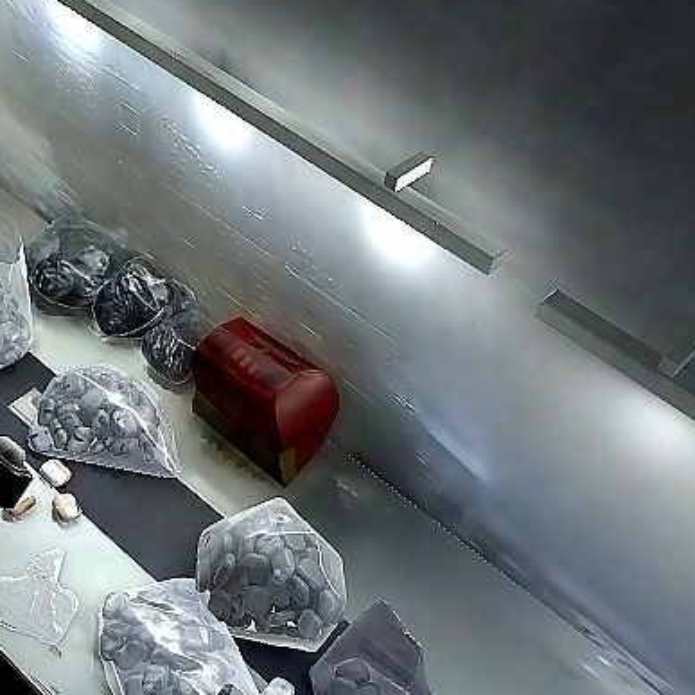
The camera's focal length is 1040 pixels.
[request] Is the surface at (x=546, y=387) more in the foreground than the surface at (x=602, y=97)? Answer in JSON.
[reply] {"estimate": false}
[request] From where the camera sits, does the surface at (x=422, y=268) lie nearer than the surface at (x=230, y=313)? Answer in JSON.
[reply] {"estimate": true}
[request] Is the surface at (x=555, y=101) in excess of 1 meter from the lens? Answer in JSON.
[reply] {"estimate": true}
[request] Can you measure the surface at (x=602, y=97) to the surface at (x=627, y=654) in metres? Answer in JSON.
[reply] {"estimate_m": 1.05}
[request] What is the distance between the camera and the surface at (x=627, y=654) in metres? Answer in JSON.
[reply] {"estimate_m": 1.94}
[request] What's the distance to the surface at (x=146, y=532) from the camera position in metres? Answer in JSON.
[reply] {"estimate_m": 2.01}
